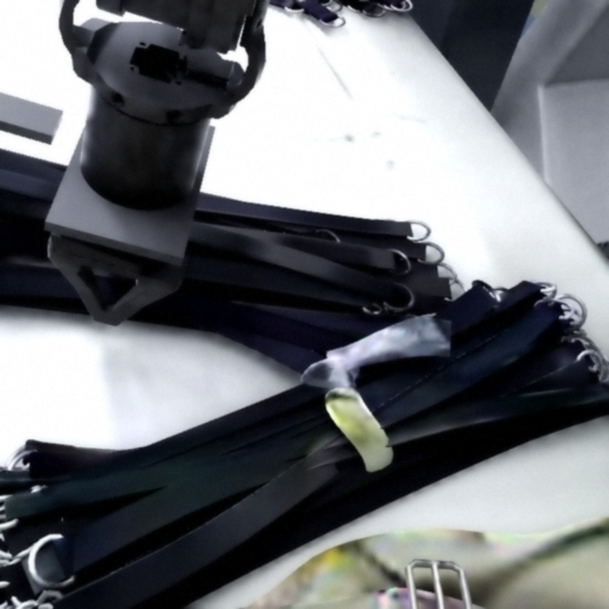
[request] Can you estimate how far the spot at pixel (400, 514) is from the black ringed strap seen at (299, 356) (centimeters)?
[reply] 10.6 cm
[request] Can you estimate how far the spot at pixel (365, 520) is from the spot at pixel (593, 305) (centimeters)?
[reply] 24.0 cm
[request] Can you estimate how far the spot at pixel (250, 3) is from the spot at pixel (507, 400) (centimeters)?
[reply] 26.6 cm
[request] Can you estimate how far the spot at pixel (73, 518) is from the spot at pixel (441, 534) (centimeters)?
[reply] 18.8 cm
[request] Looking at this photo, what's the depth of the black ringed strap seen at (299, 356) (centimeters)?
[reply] 50.2 cm
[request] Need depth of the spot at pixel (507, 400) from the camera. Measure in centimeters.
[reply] 48.3 cm
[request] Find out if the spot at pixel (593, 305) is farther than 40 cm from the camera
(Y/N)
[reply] Y
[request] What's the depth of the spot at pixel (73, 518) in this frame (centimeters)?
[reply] 39.5 cm
